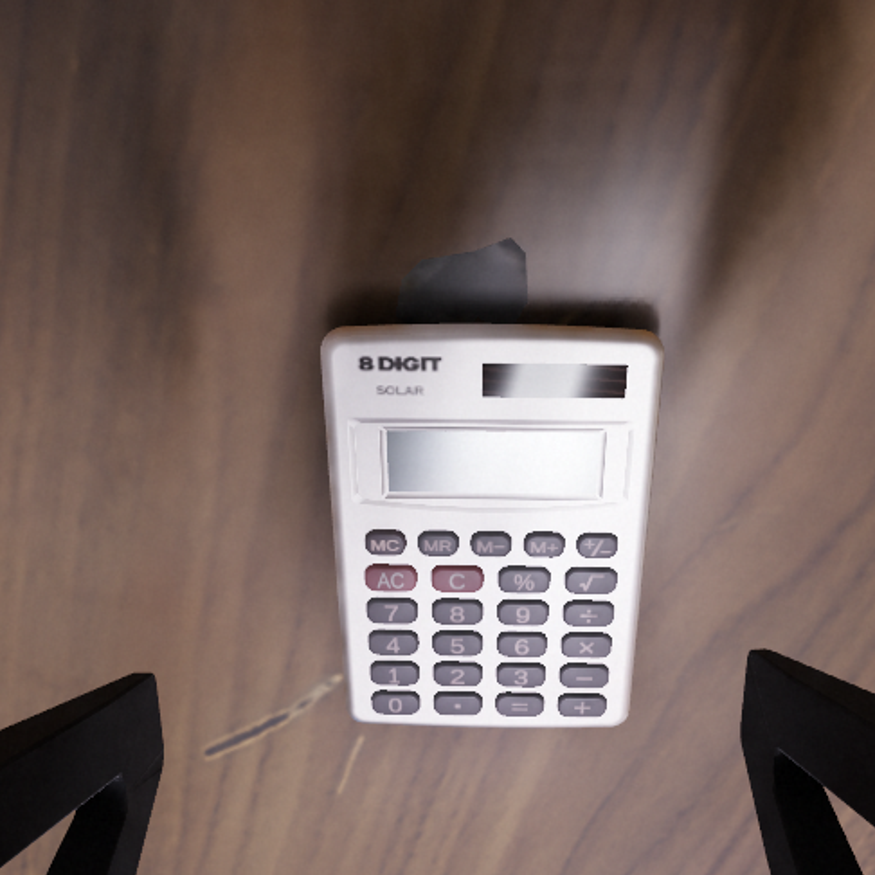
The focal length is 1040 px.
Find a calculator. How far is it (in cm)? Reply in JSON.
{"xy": [517, 573], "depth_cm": 19.1}
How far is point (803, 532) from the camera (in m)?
0.196
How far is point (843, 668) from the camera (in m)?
0.212
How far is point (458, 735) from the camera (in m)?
0.222
